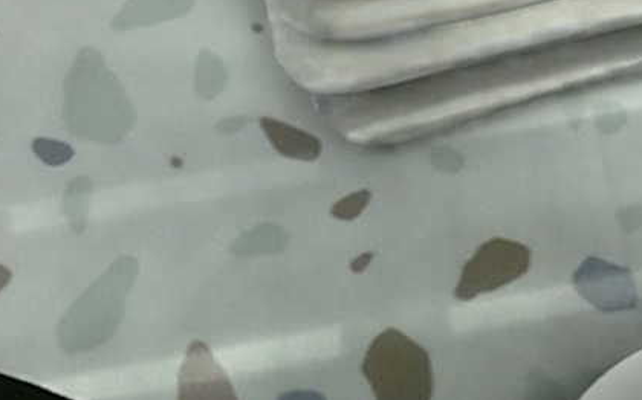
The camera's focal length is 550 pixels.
The estimated depth of the spot at 364,332 from the camera is 12.2 cm.
Measured from the camera, the spot at 48,237 is 15.0 cm away.
The vector from the spot at 364,332 to the spot at 42,251 has a length of 7.4 cm.
From the lens, the spot at 249,81 is about 14.9 cm away.
Out of the spot at 454,40 and the spot at 42,251, the one further from the camera is the spot at 42,251.
